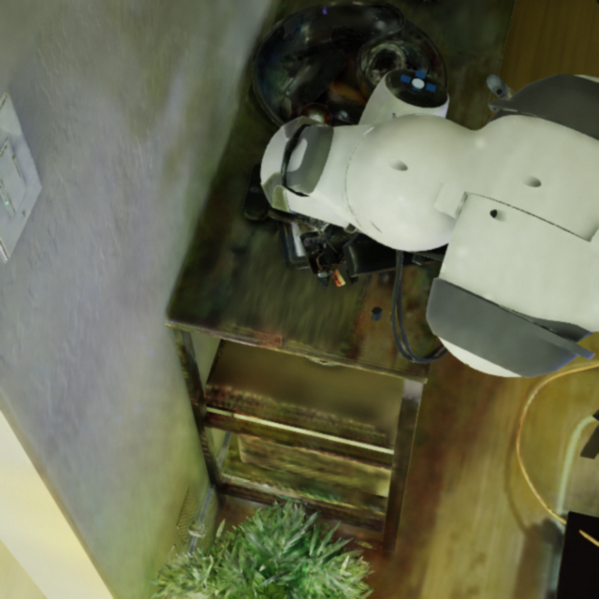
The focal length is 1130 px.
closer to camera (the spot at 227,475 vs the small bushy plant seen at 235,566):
the small bushy plant seen at 235,566
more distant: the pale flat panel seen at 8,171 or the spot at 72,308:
the spot at 72,308
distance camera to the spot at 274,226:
1.53 m
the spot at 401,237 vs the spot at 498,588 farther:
the spot at 498,588
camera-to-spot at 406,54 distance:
1.65 m
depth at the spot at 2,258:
0.92 m
